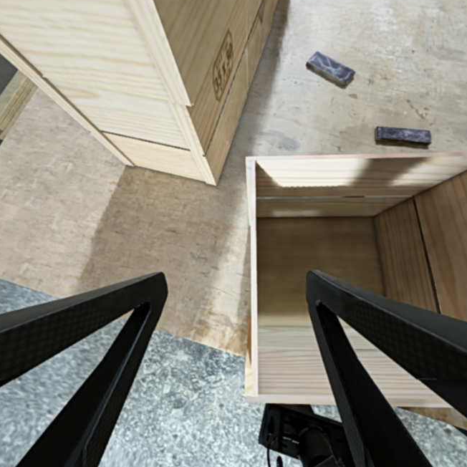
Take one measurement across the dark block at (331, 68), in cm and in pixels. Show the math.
Actual size ≈ 15.7 cm
Opposite edges: (310, 57), (350, 79)
Size in the image = √((350 − 310)² + (79 − 57)²) = 46 px
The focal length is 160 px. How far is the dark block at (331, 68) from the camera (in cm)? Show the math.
Depth = focal length × actual size ÷ size in the image = 160 × 15.7 ÷ 46 = 54.6 cm
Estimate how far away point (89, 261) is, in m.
0.442
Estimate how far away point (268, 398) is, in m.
0.171
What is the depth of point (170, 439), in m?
1.033
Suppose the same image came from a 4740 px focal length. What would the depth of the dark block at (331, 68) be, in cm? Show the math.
Depth = focal length × actual size ÷ size in the image = 4740 × 15.7 ÷ 46 = 1617.8 cm
